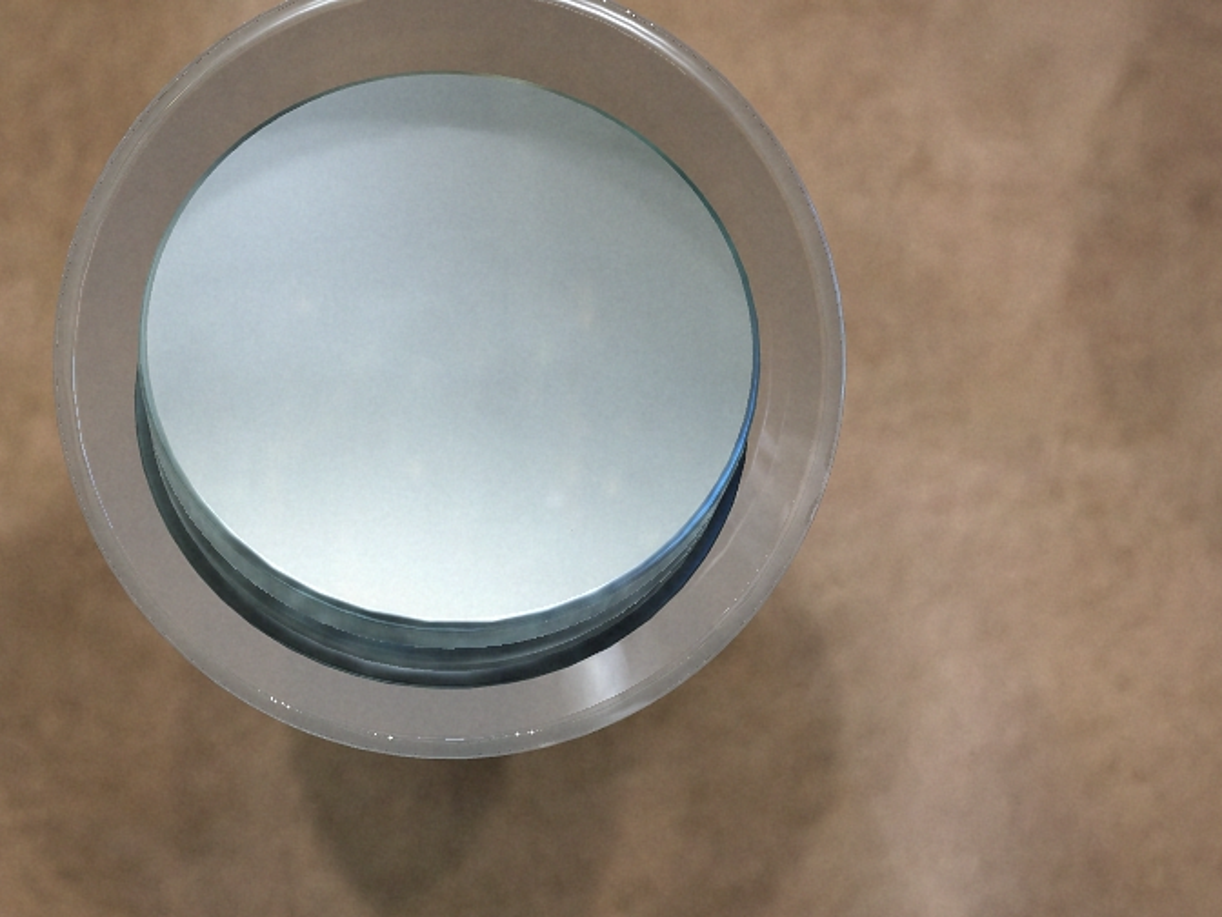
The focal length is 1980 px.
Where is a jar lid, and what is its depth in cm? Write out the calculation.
Pixel: (550, 350)
Endpoints: (136, 380), (760, 380)
Apparent span = 760 − 136 = 624 px
Actual span ≈ 4.1 cm
Depth = focal length × actual span / apparent span = 1980 × 4.1 / 624 = 13.0 cm
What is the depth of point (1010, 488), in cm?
19.2
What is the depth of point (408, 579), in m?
0.125
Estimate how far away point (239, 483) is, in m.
0.127
